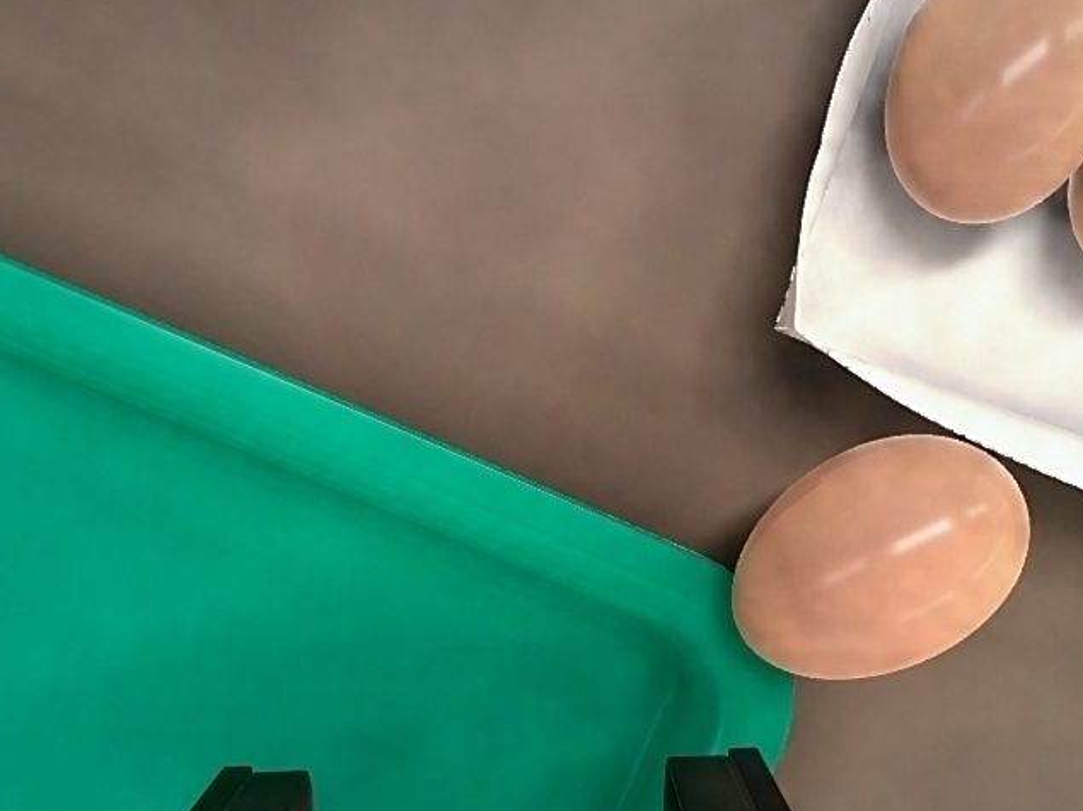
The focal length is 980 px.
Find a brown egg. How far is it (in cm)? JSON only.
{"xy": [882, 586], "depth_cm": 17.2}
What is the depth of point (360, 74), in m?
0.214
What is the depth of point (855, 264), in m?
0.222
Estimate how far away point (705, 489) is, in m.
0.230
